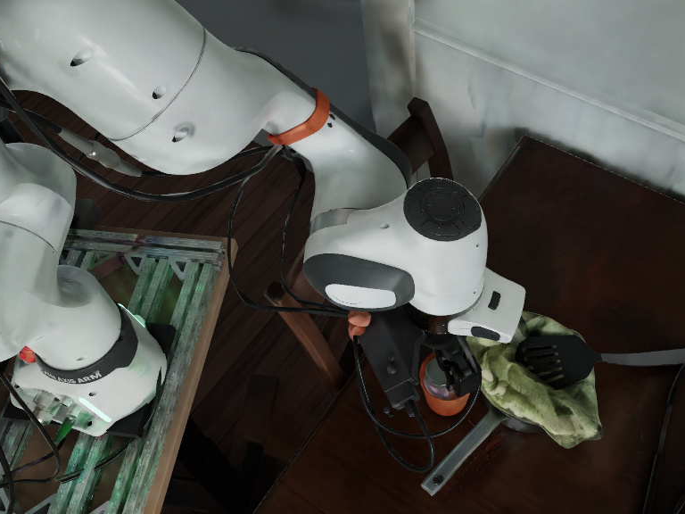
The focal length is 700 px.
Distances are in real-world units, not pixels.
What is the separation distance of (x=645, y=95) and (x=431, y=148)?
0.348 metres

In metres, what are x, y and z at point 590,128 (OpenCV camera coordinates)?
(0.434, -0.224, 1.204)

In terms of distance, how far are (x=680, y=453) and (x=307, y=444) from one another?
1.724ft

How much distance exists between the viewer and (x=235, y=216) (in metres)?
2.205

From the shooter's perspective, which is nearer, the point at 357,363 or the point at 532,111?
the point at 357,363

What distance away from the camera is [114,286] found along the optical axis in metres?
1.191

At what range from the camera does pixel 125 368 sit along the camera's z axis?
955 millimetres

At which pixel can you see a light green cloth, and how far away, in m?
(566, 418), 0.888 m

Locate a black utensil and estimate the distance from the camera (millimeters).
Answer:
(674, 389), 972 millimeters

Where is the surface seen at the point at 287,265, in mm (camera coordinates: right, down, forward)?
(-162, 25, 2088)

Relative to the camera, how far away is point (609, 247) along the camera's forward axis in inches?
44.76

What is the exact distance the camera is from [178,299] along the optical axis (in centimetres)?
112.4

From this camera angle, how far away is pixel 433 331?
743 mm

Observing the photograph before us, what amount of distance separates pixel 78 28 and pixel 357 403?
0.723m

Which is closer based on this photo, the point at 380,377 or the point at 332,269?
the point at 332,269

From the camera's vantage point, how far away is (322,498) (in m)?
0.980

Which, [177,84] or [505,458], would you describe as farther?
[505,458]

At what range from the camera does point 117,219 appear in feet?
7.369

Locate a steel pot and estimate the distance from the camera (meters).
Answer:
(491, 422), 0.937 meters

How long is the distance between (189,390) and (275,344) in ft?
2.887
